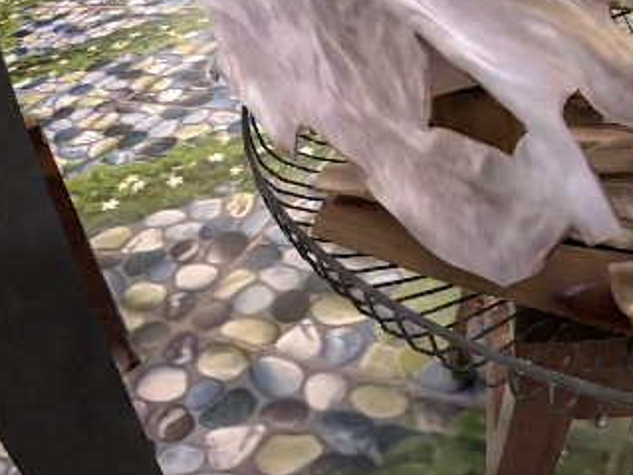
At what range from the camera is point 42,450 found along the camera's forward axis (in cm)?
28.6

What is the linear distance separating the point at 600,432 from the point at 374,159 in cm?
37.6

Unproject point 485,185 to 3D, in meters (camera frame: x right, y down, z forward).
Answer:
(0.053, -0.015, 0.235)

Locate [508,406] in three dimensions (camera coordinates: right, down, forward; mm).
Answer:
(87, 77, 331)

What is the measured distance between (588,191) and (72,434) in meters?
0.205

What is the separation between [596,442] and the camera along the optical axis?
0.540 metres

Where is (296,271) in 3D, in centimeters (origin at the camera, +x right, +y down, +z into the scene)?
(-2.0, 3.4, 76.3)

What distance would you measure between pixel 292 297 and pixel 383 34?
1.693ft

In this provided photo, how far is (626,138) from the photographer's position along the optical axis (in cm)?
33.7

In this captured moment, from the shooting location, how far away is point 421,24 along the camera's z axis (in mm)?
223

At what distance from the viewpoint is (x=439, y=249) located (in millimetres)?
265

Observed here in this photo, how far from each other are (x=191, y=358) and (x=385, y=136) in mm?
461

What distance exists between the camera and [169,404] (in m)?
0.636

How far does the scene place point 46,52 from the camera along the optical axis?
56.40 inches

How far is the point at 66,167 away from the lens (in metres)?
1.012

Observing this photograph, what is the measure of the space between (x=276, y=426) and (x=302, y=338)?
102mm

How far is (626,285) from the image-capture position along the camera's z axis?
0.253 metres
